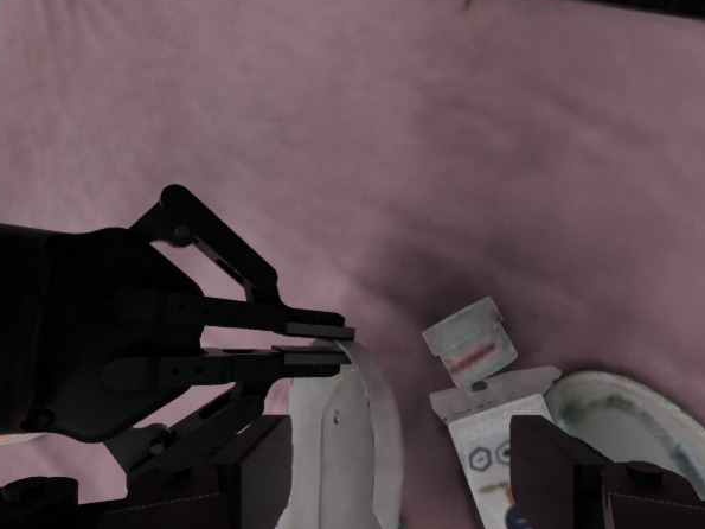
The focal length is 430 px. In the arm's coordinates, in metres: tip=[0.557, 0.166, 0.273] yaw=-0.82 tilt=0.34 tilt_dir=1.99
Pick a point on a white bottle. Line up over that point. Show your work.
White bottle: pixel (463, 368)
Where the gripper would land: (485, 386)
Offset right in the image ≈ -0.010 m
Offset up in the image ≈ 0.014 m
Image right, in the arm's axes = (cos(yaw), sin(yaw)) = (cos(-0.82), sin(-0.82)) = (0.682, -0.731)
Image up, in the arm's axes = (-sin(yaw), cos(yaw)) = (0.731, 0.682)
Move = offset right × image right + offset up × image up = -0.010 × (0.682, -0.731) + 0.014 × (0.731, 0.682) = (0.003, 0.017) m
New position = tip + move = (0.557, 0.166) + (0.003, 0.017) = (0.560, 0.183) m
Length of the move = √(0.003² + 0.017²) = 0.017 m
Lined up already (within 0.02 m)? 0.017 < 0.02, so yes
